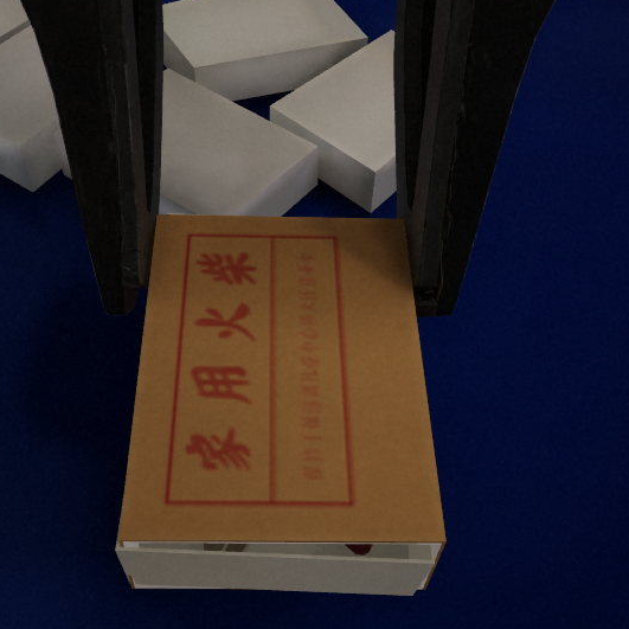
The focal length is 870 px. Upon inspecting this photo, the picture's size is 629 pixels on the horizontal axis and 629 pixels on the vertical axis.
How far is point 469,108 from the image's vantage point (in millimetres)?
105

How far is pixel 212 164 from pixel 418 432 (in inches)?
4.21

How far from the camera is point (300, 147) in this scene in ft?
0.652

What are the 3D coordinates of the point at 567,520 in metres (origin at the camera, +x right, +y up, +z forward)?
(0.045, -0.037, 0.158)

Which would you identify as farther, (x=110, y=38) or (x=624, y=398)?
(x=624, y=398)

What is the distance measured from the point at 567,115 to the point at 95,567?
0.549 ft

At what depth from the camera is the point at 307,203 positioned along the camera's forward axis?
20.6cm

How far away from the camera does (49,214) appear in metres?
0.199

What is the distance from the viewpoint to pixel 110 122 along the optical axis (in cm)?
10.3

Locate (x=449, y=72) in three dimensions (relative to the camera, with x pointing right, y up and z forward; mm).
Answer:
(16, 29, 103)

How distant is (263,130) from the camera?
0.662ft

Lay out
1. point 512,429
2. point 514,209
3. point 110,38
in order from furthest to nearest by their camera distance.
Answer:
point 514,209, point 512,429, point 110,38

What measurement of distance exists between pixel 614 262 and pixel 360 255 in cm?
10.0

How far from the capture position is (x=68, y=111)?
0.102 metres

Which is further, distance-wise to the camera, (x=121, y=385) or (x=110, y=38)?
(x=121, y=385)

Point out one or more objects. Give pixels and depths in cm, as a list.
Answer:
- tan matchbox [220, 448]: 10.1 cm

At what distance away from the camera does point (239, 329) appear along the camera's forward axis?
0.368 feet

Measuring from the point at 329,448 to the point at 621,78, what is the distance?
18.6 centimetres
